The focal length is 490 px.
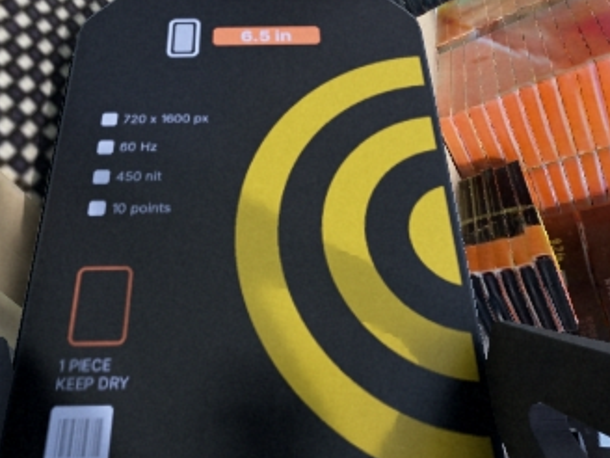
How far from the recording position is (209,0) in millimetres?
122

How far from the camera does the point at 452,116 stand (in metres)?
0.510

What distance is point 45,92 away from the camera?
116mm

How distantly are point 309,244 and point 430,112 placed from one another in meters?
0.043

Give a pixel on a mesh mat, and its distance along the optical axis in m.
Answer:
(12, 112), 0.107 m

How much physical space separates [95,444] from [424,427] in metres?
0.056

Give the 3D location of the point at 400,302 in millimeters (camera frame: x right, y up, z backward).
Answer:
(17, -13, -94)

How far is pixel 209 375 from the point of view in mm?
86

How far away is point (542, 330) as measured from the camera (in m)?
0.077

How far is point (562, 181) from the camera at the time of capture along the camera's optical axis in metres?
0.546

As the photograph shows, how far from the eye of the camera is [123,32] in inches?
4.55

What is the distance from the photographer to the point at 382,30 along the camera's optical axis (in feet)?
0.399

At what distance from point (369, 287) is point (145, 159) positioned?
5.4 centimetres

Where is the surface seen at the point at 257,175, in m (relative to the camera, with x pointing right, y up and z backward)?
(-0.011, 0.012, -0.103)
